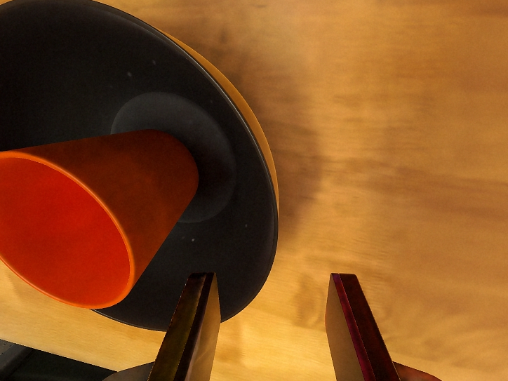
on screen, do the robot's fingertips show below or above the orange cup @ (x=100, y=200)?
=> Below.
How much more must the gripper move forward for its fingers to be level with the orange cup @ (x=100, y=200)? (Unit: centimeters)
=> 2.6 cm.
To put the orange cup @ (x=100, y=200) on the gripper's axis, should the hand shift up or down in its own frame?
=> Up.
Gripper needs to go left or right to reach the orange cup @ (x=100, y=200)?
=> Left.
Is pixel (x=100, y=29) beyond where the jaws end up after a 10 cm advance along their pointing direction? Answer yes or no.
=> No.
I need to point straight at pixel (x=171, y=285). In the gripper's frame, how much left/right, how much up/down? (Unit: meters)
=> 0.068 m left / 0.077 m down.
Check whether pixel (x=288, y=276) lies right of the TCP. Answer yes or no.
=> Yes.
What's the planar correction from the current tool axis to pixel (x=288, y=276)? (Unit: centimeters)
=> 1.4 cm right / 8.8 cm down.
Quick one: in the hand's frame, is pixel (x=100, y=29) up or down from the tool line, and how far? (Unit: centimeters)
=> 7.7 cm up.
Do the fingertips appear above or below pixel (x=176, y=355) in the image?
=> Above.
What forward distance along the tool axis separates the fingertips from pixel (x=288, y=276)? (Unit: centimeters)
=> 10.1 cm.
